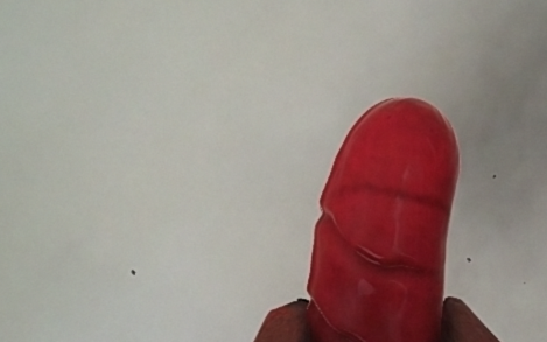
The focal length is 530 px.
the red sausage seen at x=414, y=178 depth from viewpoint - 3.9 inches
range to the point at x=503, y=99 - 7.4 inches
the point at x=280, y=255 depth estimate - 7.9 inches
